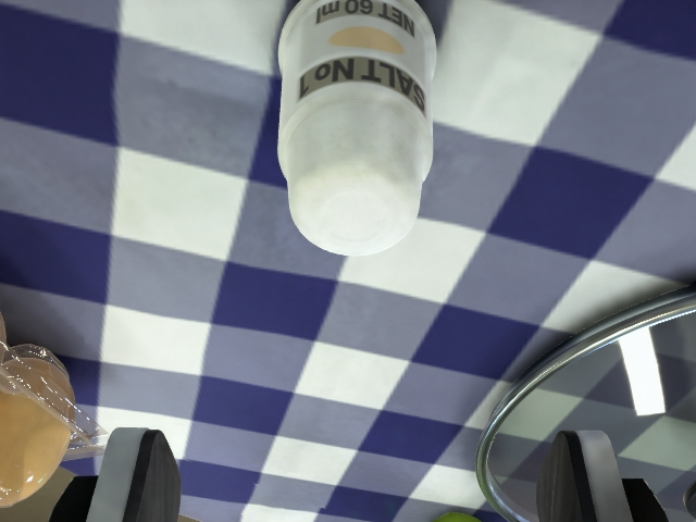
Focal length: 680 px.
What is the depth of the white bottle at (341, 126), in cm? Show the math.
Actual span ≈ 3.5 cm
Opposite edges: (279, 126), (432, 128)
Span in pixels = √((432 − 279)² + (128 − 126)²) = 153 px
Distance = focal length × actual span / span in pixels = 680 × 3.5 / 153 = 15.6 cm
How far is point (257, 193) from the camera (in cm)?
23.4
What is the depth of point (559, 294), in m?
0.267
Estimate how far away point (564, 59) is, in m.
0.197
